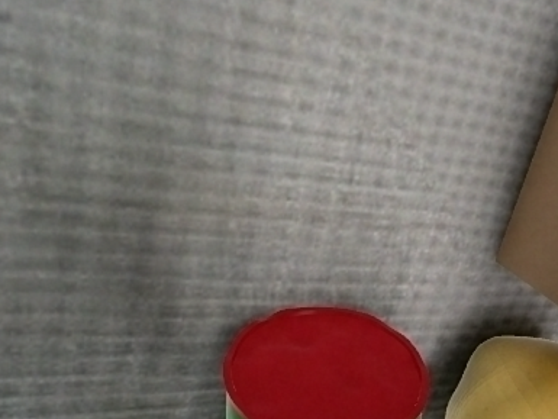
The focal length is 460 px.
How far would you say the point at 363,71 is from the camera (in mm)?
158

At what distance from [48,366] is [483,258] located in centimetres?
17.6

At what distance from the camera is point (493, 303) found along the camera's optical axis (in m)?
0.214

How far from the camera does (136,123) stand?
14.5cm

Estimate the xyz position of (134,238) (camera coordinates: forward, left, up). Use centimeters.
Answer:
(15.8, 4.8, -0.9)

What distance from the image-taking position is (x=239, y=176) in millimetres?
160

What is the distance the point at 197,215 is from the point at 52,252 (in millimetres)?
46

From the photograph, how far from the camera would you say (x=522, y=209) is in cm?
19.1

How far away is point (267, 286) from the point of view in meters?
0.178

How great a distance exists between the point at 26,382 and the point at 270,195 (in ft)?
0.343

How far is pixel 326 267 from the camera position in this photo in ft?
0.598

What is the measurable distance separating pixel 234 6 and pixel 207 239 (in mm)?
78

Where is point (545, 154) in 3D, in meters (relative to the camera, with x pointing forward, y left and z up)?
(0.182, -0.109, 0.023)

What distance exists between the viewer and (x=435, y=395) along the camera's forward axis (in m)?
0.225

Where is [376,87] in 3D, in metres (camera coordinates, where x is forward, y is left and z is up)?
(0.161, -0.035, 0.044)

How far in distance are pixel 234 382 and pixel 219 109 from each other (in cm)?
8.6

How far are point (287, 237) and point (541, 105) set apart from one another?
11.7 cm

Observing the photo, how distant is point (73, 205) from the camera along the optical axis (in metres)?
0.149
